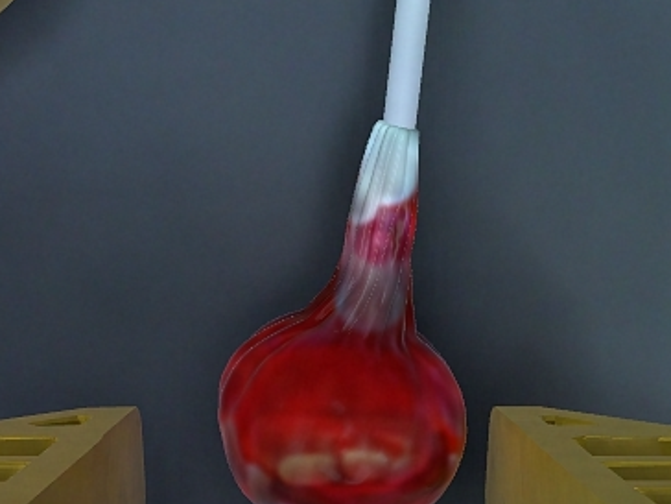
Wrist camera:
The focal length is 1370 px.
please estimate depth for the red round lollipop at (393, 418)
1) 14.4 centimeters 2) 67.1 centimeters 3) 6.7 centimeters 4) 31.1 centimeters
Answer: 1
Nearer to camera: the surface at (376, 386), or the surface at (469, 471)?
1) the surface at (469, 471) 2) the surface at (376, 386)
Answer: 2
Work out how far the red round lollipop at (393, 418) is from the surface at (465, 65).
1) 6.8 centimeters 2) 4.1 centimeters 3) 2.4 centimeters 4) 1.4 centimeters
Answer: 2
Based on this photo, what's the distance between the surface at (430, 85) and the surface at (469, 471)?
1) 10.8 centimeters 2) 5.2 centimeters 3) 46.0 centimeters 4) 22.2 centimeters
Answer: 2
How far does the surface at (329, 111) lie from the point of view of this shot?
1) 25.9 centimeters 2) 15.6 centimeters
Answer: 2
